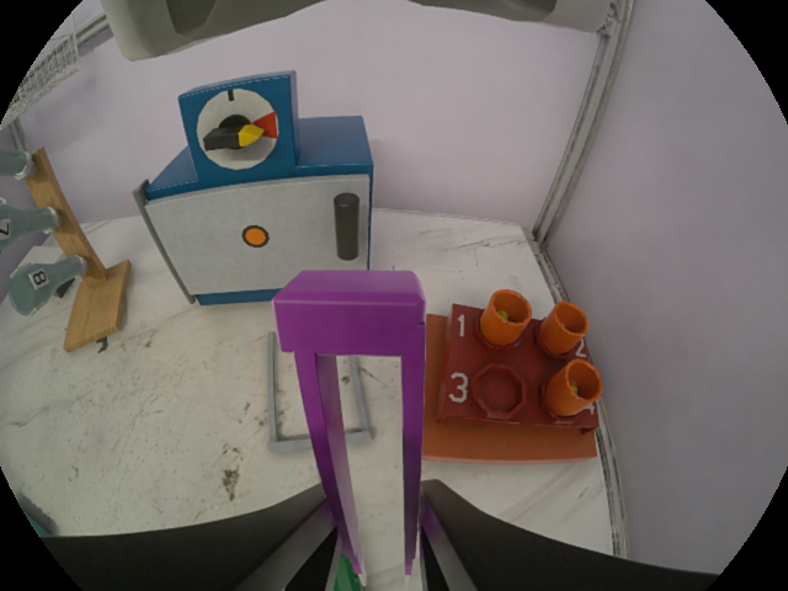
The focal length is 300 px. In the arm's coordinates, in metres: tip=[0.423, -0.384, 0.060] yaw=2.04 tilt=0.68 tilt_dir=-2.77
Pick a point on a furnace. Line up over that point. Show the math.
Furnace: at (256, 156)
Where the gripper would land: (371, 503)
Error right in the picture ≈ -0.096 m
Error up in the picture ≈ 0.195 m
Picture right, in the arm's axes = (cos(yaw), sin(yaw)) = (cos(2.04), sin(2.04)) = (-0.452, 0.892)
Picture up, in the arm's axes = (-sin(yaw), cos(yaw)) = (-0.892, -0.452)
Move = error right × picture right + error up × picture up = -0.096 × (-0.452, 0.892) + 0.195 × (-0.892, -0.452) = (-0.131, -0.174) m
Goal = tip + move = (0.423, -0.384) + (-0.131, -0.174) = (0.292, -0.558) m
Distance to move = √((-0.131)² + (-0.174)²) = 0.218 m
Lined up already (within 0.02 m)? 0.218 ≥ 0.02, so no
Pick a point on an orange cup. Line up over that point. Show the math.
Orange cup: at (573, 403)
Where the gripper would land: (371, 503)
Error right in the picture ≈ 0.138 m
Error up in the picture ≈ 0.054 m
Picture right, in the arm's axes = (cos(yaw), sin(yaw)) = (cos(2.04), sin(2.04)) = (-0.452, 0.892)
Picture up, in the arm's axes = (-sin(yaw), cos(yaw)) = (-0.892, -0.452)
Move = error right × picture right + error up × picture up = 0.138 × (-0.452, 0.892) + 0.054 × (-0.892, -0.452) = (-0.111, 0.099) m
Goal = tip + move = (0.423, -0.384) + (-0.111, 0.099) = (0.312, -0.285) m
Distance to move = √((-0.111)² + 0.099²) = 0.149 m
Lined up already (within 0.02 m)? 0.149 ≥ 0.02, so no
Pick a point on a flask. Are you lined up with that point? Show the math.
Flask: at (73, 269)
Where the gripper would land: (371, 503)
Error right in the picture ≈ -0.383 m
Error up in the picture ≈ 0.157 m
Picture right, in the arm's axes = (cos(yaw), sin(yaw)) = (cos(2.04), sin(2.04)) = (-0.452, 0.892)
Picture up, in the arm's axes = (-sin(yaw), cos(yaw)) = (-0.892, -0.452)
Move = error right × picture right + error up × picture up = -0.383 × (-0.452, 0.892) + 0.157 × (-0.892, -0.452) = (0.033, -0.413) m
Goal = tip + move = (0.423, -0.384) + (0.033, -0.413) = (0.456, -0.797) m
Distance to move = √(0.033² + (-0.413)²) = 0.414 m
Lined up (within 0.02 m)? 0.414 ≥ 0.02, so no
